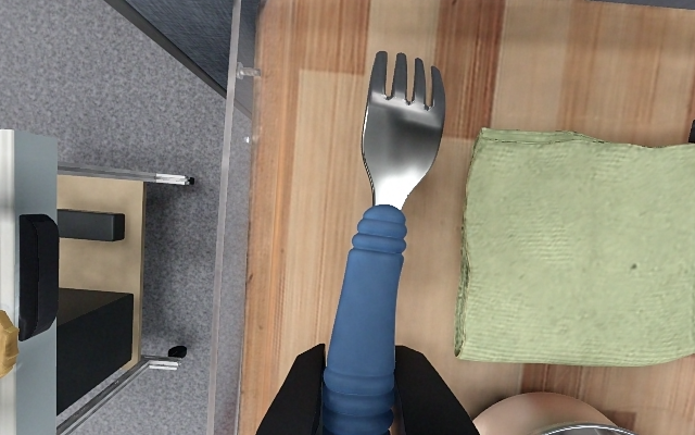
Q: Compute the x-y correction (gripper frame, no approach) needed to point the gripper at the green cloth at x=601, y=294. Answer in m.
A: 0.110 meters to the right and 0.017 meters up
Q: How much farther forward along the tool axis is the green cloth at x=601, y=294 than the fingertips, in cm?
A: about 2.7 centimeters
